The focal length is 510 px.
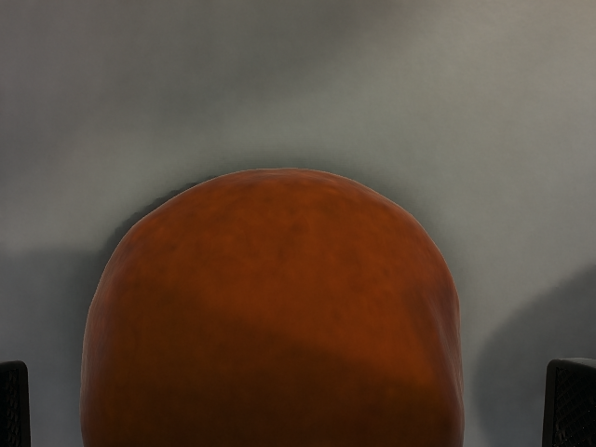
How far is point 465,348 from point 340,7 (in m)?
0.10

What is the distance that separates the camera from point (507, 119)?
125 mm

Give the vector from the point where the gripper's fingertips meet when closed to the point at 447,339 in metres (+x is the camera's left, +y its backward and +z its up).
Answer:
(-0.030, -0.003, 0.014)

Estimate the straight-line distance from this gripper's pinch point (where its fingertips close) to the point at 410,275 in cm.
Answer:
3.5

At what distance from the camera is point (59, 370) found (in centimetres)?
14.3

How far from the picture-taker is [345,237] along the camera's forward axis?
0.10 meters

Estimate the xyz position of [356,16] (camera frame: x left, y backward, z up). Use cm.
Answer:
(-1.3, -11.5, 4.7)

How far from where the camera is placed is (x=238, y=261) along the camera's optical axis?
0.09 metres

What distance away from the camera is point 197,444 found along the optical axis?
0.08 metres

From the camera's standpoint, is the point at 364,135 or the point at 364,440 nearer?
the point at 364,440

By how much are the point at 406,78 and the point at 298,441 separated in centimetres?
8.5

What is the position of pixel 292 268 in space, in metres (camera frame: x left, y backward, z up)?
(0.001, -0.089, -0.008)

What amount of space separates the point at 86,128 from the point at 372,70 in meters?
0.07

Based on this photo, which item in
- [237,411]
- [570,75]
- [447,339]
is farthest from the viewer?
[570,75]

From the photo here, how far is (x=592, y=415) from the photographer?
0.09 meters

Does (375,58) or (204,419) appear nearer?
(204,419)

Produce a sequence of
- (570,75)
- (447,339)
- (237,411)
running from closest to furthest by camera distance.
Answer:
(237,411)
(447,339)
(570,75)

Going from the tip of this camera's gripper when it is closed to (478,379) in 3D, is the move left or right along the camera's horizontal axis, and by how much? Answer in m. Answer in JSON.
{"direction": "right", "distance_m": 0.054}

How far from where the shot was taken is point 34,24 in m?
0.11

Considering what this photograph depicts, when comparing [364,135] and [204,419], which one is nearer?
[204,419]

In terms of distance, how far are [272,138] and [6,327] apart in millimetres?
89

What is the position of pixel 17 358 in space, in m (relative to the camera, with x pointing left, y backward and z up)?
(0.078, -0.141, -0.037)

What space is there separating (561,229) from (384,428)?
88 mm

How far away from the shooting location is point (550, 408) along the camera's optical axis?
9.7 cm

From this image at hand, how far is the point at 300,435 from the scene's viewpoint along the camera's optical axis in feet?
0.24

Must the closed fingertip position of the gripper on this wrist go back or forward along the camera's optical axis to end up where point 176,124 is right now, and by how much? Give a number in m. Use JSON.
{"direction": "forward", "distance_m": 0.022}

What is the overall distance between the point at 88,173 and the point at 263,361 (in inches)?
2.89
